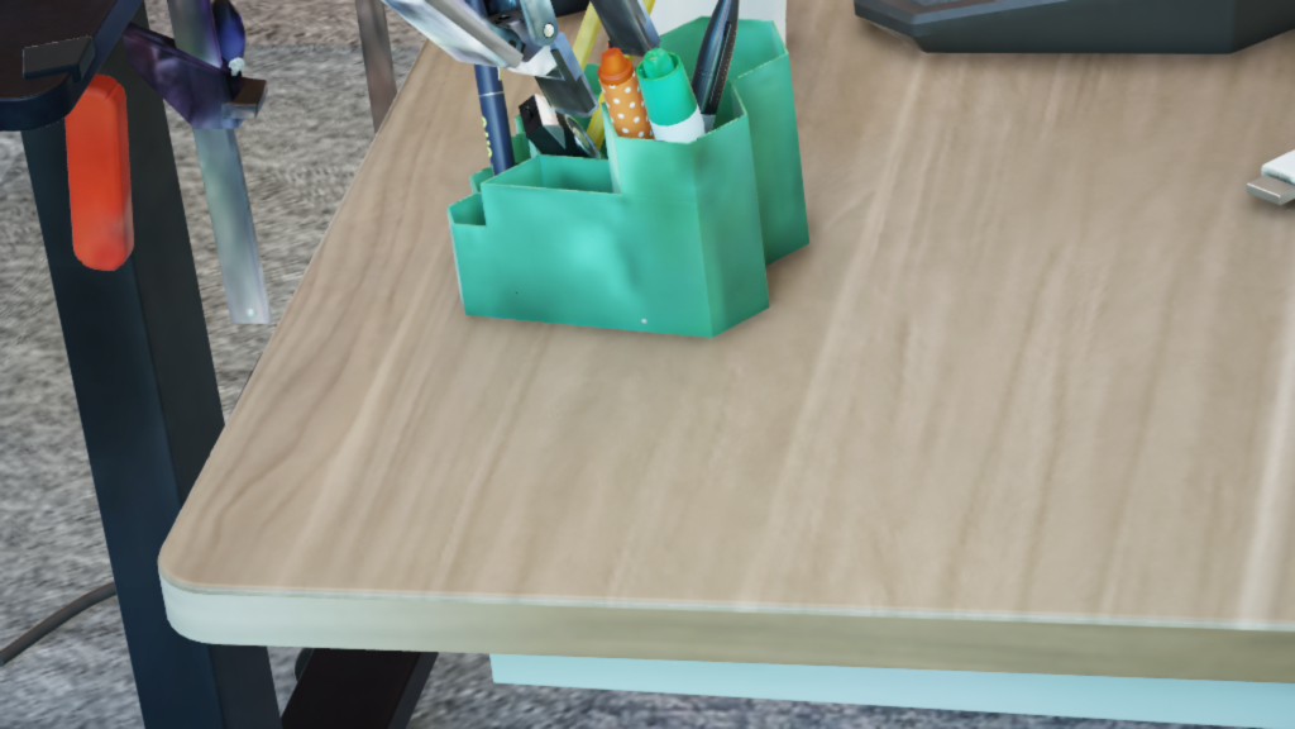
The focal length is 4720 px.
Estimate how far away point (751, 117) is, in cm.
184.2
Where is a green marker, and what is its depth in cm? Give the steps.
Location: (696, 128)
Edges: (655, 137), (702, 119)
Size in the image = √((702 − 655)² + (137 − 119)²) = 50 px
Actual size ≈ 1.9 cm
Depth = focal length × actual size ÷ size in the image = 4720 × 1.9 ÷ 50 = 179.4 cm
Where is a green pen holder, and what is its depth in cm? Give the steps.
Location: (612, 222)
Edges: (446, 208), (801, 169)
Size in the image = √((801 − 446)² + (208 − 169)²) = 357 px
Actual size ≈ 14.1 cm
Depth = focal length × actual size ÷ size in the image = 4720 × 14.1 ÷ 357 = 186.4 cm
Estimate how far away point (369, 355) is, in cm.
184.9
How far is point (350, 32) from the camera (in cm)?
377.5
